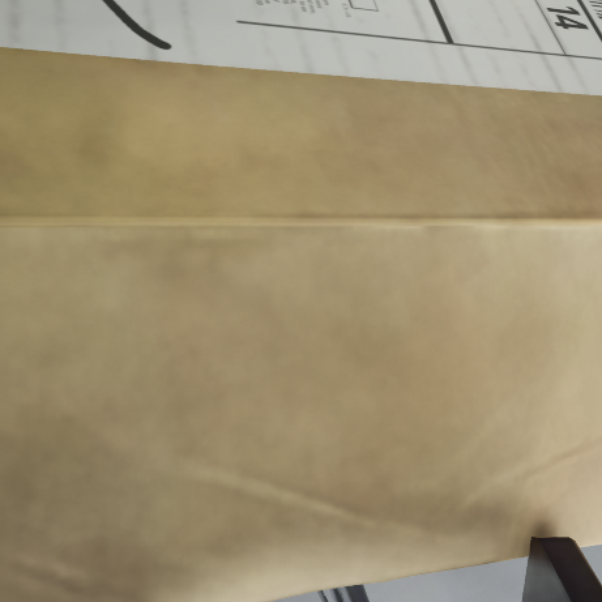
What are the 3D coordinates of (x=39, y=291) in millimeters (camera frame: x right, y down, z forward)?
(-32, -1, 79)

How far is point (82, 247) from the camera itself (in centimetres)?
8.0

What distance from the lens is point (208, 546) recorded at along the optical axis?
0.096 metres

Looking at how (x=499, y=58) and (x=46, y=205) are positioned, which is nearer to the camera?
(x=46, y=205)

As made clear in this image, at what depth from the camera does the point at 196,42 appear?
99mm

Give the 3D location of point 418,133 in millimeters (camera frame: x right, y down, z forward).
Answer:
(19, -27, 105)

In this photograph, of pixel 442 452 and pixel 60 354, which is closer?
pixel 60 354

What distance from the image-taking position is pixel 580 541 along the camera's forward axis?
4.73 inches

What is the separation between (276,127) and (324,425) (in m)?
0.045

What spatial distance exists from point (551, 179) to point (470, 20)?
0.124 feet

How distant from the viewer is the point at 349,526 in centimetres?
10.4

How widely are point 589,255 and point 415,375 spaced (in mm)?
36

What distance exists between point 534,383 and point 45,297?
78mm

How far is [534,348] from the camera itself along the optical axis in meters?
0.109

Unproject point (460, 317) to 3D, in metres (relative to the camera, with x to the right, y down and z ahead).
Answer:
(0.025, 0.003, 0.102)

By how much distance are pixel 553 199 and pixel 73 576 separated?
0.298 feet

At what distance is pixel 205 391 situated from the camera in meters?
0.090

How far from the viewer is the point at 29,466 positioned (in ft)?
0.267

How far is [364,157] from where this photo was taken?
9.8 centimetres

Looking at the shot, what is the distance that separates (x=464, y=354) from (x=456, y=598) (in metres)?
0.819

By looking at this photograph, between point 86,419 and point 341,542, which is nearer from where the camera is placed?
point 86,419
